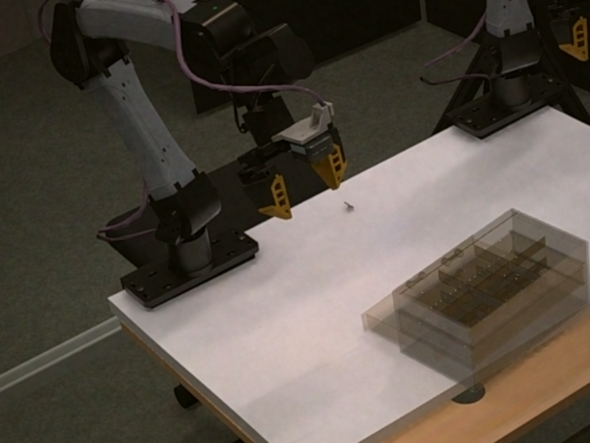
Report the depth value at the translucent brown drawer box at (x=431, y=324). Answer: 6.2 feet
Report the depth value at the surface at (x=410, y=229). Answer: 7.3 feet
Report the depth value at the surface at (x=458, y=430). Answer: 6.1 feet
